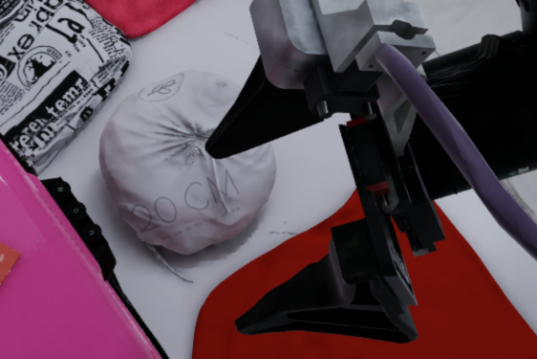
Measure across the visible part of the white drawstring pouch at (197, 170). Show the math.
Physical span ≈ 15.6 cm
Edges: (125, 98), (249, 222)
Span in the image = √((249 - 125)² + (222 - 98)²) = 175 px
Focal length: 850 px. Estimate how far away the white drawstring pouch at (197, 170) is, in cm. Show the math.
Distance from the camera = focal length · physical span / span in the image = 850 · 15.6 / 175 = 75.8 cm
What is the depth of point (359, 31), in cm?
25.7
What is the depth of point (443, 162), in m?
0.34
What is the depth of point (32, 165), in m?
0.83
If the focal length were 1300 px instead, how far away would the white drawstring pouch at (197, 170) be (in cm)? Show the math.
Distance from the camera = focal length · physical span / span in the image = 1300 · 15.6 / 175 = 115.9 cm
